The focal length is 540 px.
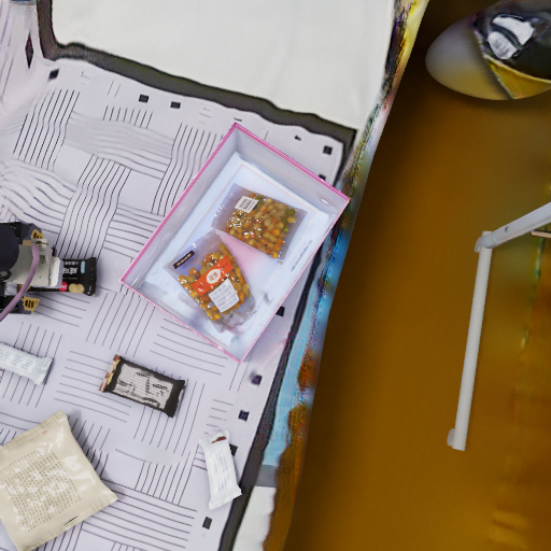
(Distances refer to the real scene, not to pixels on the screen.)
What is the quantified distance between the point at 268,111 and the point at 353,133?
14.8cm

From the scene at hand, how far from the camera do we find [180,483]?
816 millimetres

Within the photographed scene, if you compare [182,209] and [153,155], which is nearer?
[182,209]

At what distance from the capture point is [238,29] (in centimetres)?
93.0

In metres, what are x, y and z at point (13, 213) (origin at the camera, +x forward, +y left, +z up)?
(0.875, 0.422, 0.100)

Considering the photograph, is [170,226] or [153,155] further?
[153,155]

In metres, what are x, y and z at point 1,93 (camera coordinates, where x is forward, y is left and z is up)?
(0.911, 0.459, 0.306)

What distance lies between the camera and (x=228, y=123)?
0.908 metres

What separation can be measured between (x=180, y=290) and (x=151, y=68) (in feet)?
1.264

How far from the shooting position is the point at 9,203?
34.58 inches

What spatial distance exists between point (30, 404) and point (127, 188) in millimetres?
367

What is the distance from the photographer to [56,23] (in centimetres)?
92.8

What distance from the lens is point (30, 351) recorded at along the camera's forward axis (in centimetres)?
84.4

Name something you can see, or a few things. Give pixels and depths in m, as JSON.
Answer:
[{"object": "beige snack packet", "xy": [38, 489], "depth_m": 0.775}, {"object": "pink box", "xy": [238, 166], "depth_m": 0.888}, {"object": "black cracker pack", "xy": [118, 382], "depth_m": 0.823}, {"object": "white snack bar", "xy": [222, 465], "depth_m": 0.808}, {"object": "clear peanut bag", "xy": [212, 273], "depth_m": 0.833}]

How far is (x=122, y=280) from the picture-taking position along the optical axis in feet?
2.466

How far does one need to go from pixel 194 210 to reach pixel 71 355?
11.67 inches

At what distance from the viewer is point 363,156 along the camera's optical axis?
920mm
